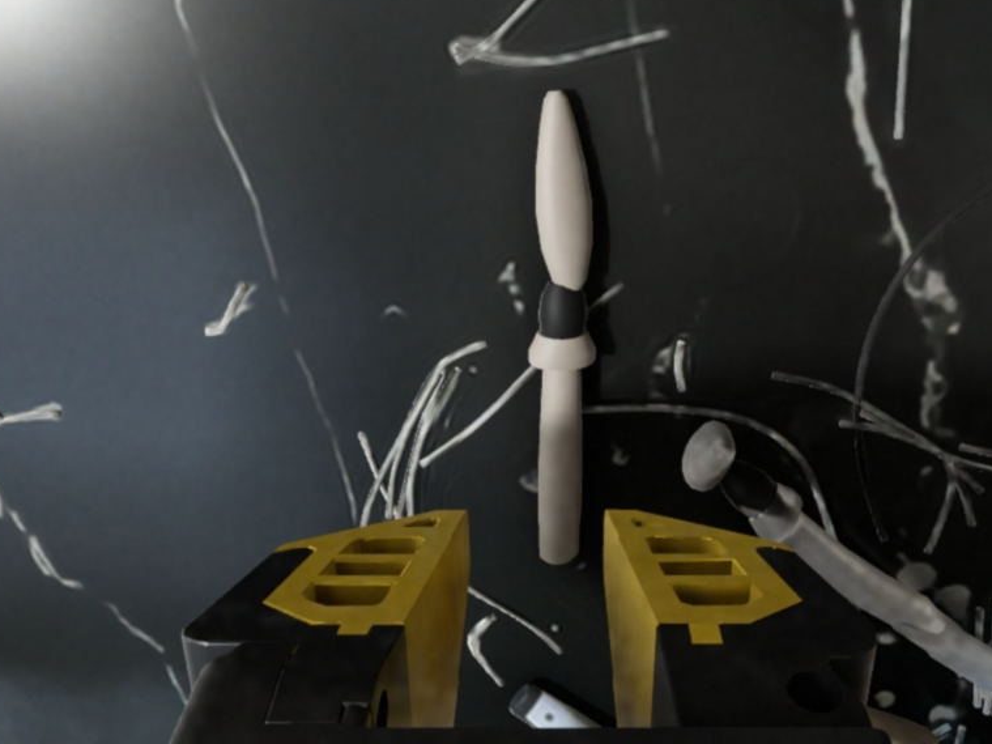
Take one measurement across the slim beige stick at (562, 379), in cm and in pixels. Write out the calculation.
True span ≈ 9.9 cm
Edge pixels: (562, 91), (562, 563)
Span in pixels = 563 − 91 = 472 px
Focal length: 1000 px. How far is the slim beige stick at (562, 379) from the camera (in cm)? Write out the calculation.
Depth = focal length × true span / span in pixels = 1000 × 9.9 / 472 = 21.0 cm
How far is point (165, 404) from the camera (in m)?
0.209
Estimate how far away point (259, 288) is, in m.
0.200
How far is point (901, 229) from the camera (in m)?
0.194
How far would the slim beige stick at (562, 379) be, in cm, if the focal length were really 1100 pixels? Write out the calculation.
Depth = focal length × true span / span in pixels = 1100 × 9.9 / 472 = 23.1 cm
